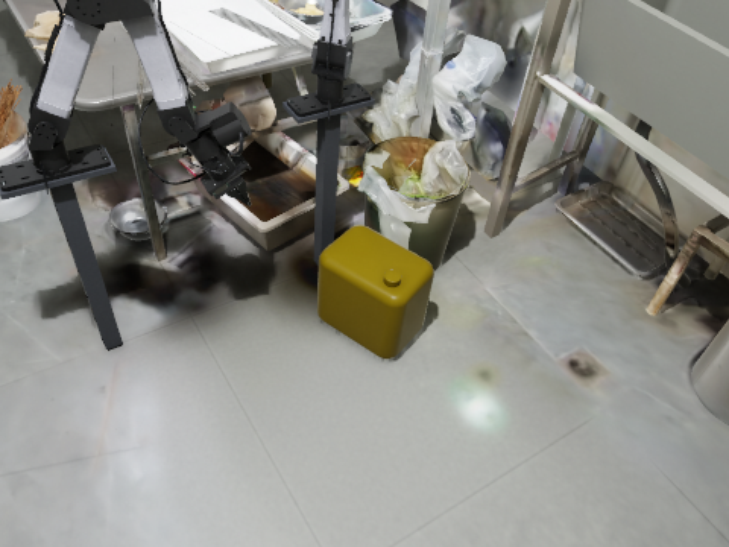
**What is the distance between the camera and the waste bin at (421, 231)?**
Approximately 1.77 meters

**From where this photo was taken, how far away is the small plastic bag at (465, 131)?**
Approximately 1.87 meters

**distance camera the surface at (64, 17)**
Approximately 1.07 meters

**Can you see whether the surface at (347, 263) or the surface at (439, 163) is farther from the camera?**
The surface at (439, 163)

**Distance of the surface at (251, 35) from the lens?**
Approximately 1.75 meters

